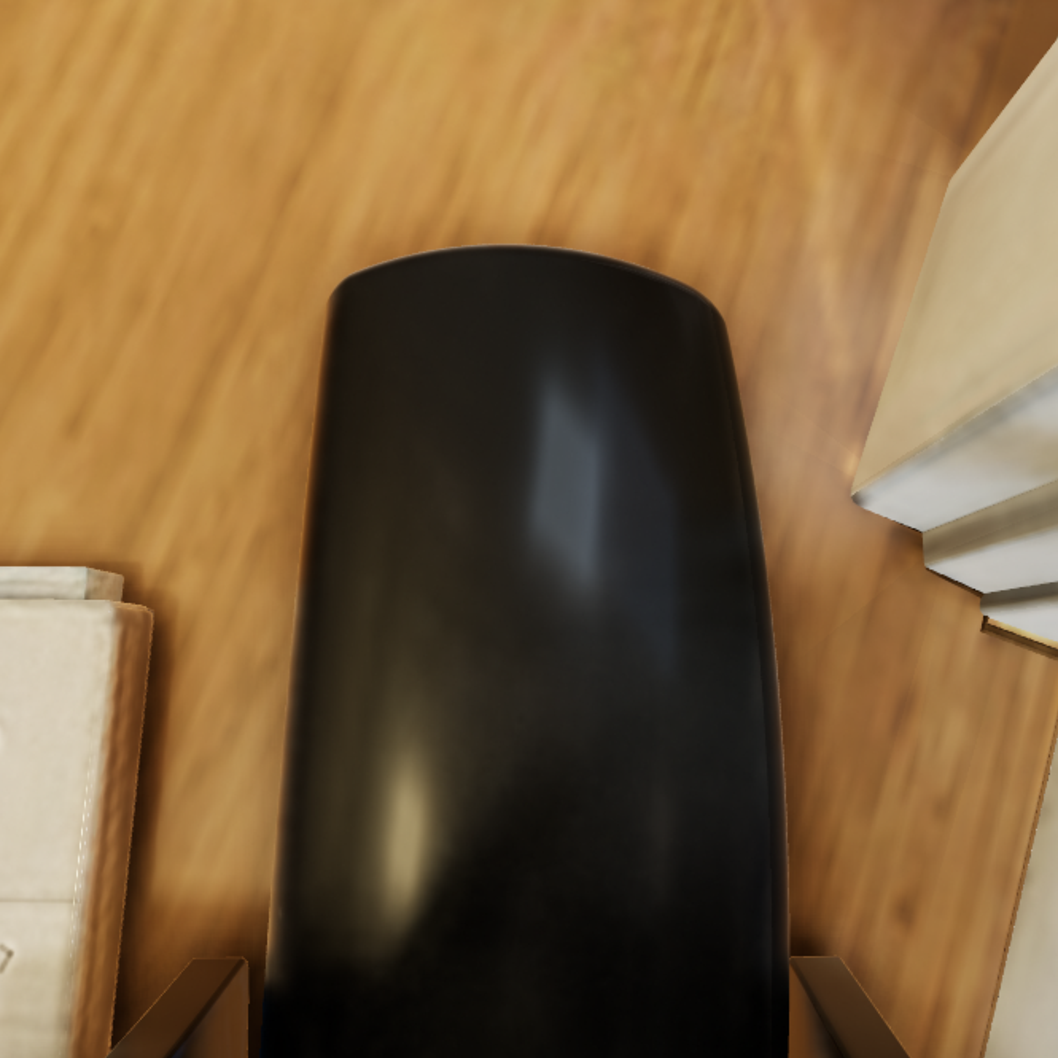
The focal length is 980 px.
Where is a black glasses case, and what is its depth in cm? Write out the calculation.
Pixel: (602, 872)
Endpoints: (281, 745), (784, 767)
Size in pixels = √((784 - 281)² + (767 - 745)²) = 503 px
True size ≈ 6.1 cm
Depth = focal length · true size / size in pixels = 980 · 6.1 / 503 = 11.9 cm
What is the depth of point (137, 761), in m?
0.138
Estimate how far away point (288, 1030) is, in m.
0.108
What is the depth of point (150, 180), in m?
0.162
